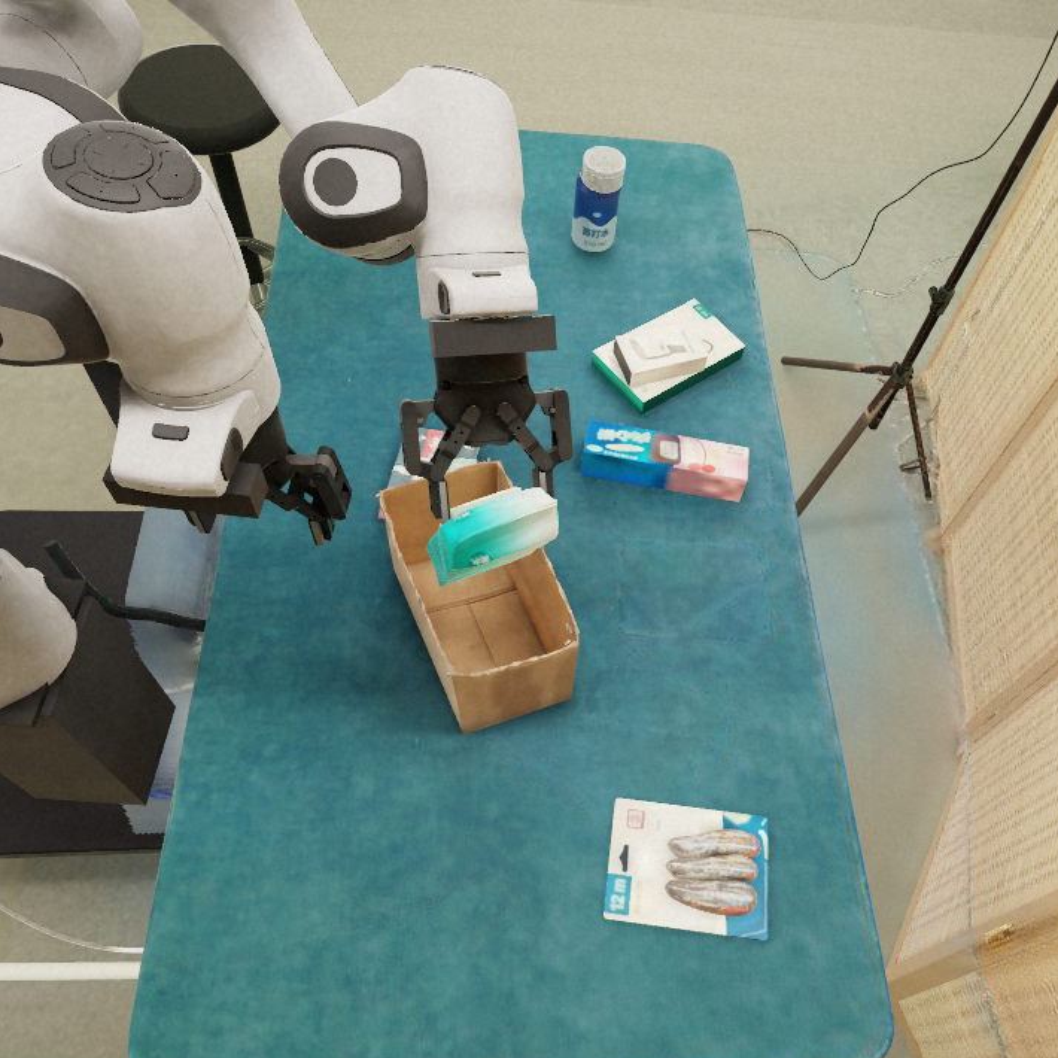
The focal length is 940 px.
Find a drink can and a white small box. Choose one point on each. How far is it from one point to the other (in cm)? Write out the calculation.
Drink can: at (593, 222), depth ≈ 135.5 cm
White small box: at (668, 355), depth ≈ 124.2 cm
Offset across the image ≈ 24.1 cm
Depth offset = 135.5 - 124.2 = 11.3 cm
Straight-line distance = √(offset across the image² + depth offset²) = √(24.1² + 11.3²) = 26.6 cm
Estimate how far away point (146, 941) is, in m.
0.866
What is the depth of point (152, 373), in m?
0.548
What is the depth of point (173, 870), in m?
0.898
